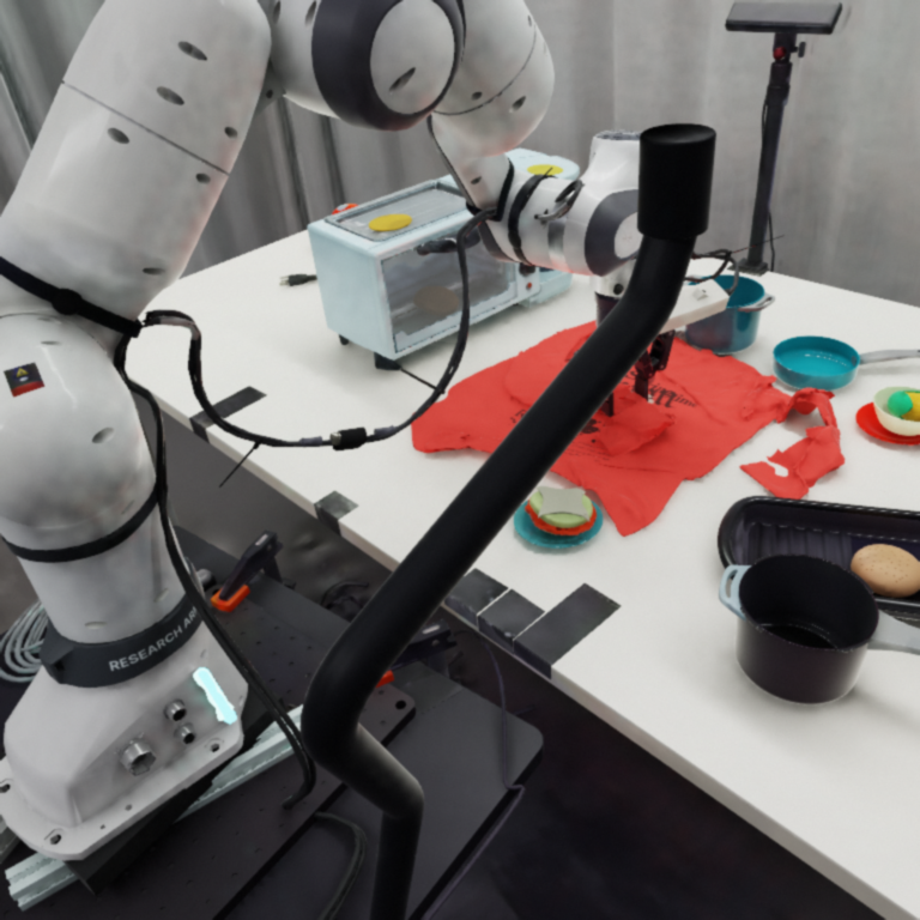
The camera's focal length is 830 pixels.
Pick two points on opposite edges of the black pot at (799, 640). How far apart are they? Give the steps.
Actual size ≈ 12.6 cm
Edges: (734, 647), (877, 605)
Size in the image = √((877 - 734)² + (647 - 605)²) = 149 px
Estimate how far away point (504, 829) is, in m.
1.498
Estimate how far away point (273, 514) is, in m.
2.316
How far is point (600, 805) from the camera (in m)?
1.518
